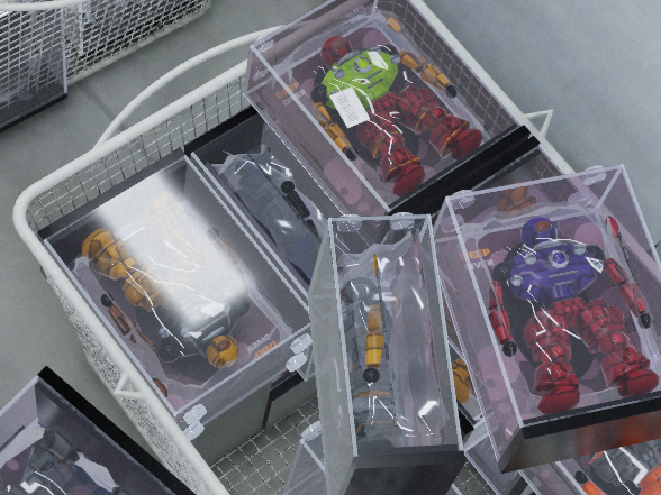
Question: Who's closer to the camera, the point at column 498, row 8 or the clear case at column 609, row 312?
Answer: The clear case at column 609, row 312.

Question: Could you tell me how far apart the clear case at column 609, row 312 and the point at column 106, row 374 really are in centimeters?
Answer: 29.2 cm.

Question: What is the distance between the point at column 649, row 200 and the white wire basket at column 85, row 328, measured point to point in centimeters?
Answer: 29.0 cm.

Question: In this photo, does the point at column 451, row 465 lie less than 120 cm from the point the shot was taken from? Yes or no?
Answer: Yes.

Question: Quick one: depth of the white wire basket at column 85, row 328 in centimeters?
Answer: 79.0 cm.

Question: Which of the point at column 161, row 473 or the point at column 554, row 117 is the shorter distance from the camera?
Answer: The point at column 161, row 473.

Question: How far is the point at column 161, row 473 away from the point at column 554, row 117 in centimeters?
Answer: 33.2 cm.

